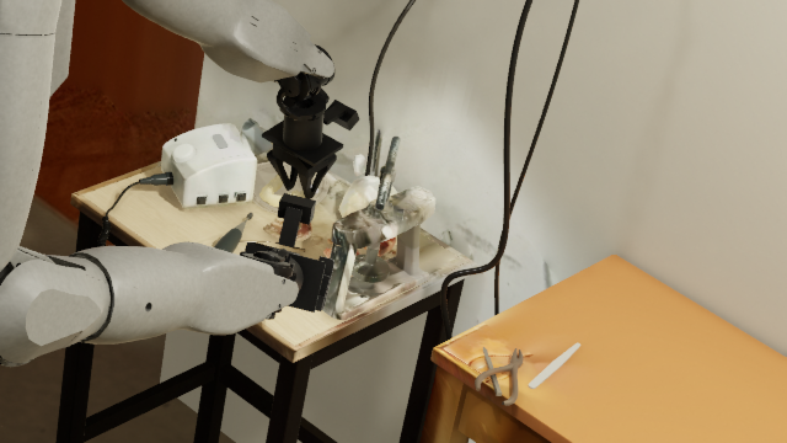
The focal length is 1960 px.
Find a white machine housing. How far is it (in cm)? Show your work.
Location: (189, 158)
Edges: (140, 180), (256, 160)
Size in pixels = √((256 − 140)² + (180 − 160)²) = 118 px
Actual size ≈ 17.2 cm
Distance = focal length × actual size ÷ size in pixels = 1960 × 17.2 ÷ 118 = 285.7 cm
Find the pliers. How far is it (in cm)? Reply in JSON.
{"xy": [513, 367], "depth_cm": 243.4}
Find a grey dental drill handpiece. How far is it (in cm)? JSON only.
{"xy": [225, 243], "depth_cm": 275.3}
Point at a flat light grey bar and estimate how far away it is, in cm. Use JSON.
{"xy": [536, 382], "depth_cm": 243.1}
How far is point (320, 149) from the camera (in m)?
2.847
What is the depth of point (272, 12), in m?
2.694
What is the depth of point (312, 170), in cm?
284.7
